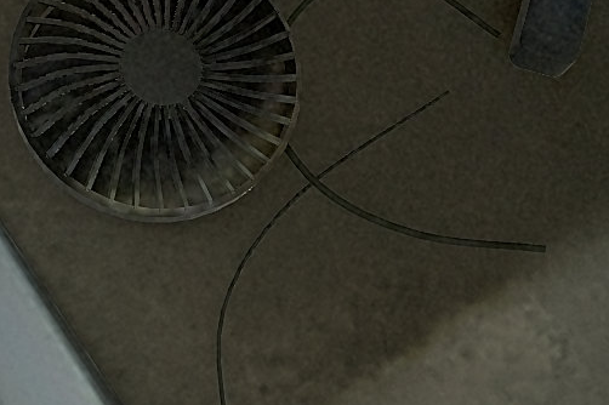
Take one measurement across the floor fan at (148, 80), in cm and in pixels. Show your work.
Physical size ≈ 20.7 cm
Edge pixels: (8, 80), (301, 80)
Size in pixels = 301 - 8 = 293 px
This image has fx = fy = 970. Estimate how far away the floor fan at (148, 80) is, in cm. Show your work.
Depth = focal length · physical size / size in pixels = 970 · 20.7 / 293 = 68.5 cm
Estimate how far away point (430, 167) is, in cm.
77.0
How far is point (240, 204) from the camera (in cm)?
73.7
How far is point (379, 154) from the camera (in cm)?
76.8
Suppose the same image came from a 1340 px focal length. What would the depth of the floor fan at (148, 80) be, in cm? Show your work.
Depth = focal length · physical size / size in pixels = 1340 · 20.7 / 293 = 94.7 cm
